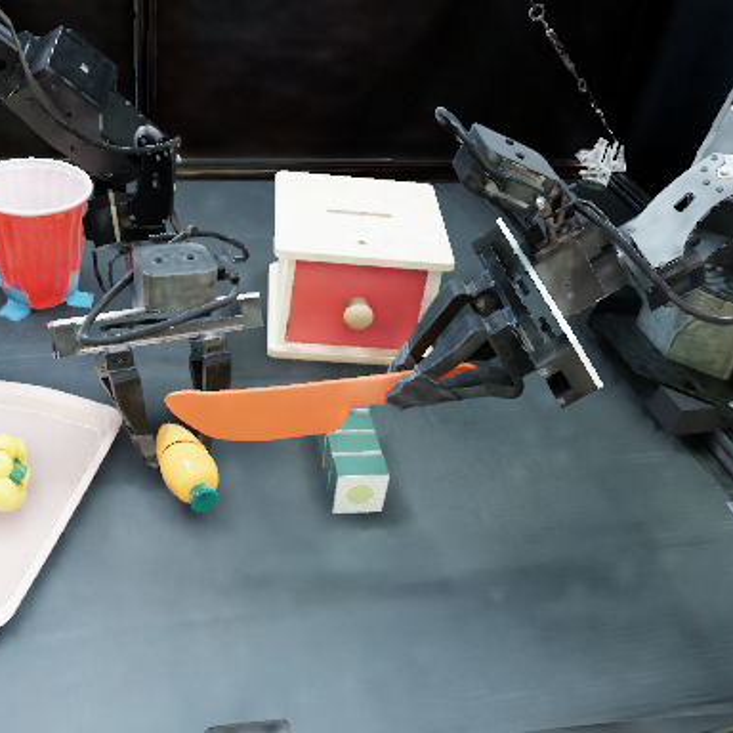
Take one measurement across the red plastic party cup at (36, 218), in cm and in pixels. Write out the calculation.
True span ≈ 13.5 cm
Endpoints: (25, 158), (52, 307)
Span in pixels = √((52 - 25)² + (307 - 158)²) = 151 px
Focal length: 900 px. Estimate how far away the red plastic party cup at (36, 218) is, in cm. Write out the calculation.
Distance = focal length × true span / span in pixels = 900 × 13.5 / 151 = 80.5 cm
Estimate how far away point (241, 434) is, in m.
0.571
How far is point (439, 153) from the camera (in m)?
1.142
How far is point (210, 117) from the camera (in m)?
1.034
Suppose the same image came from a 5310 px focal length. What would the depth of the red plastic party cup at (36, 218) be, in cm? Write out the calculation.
Distance = focal length × true span / span in pixels = 5310 × 13.5 / 151 = 474.7 cm
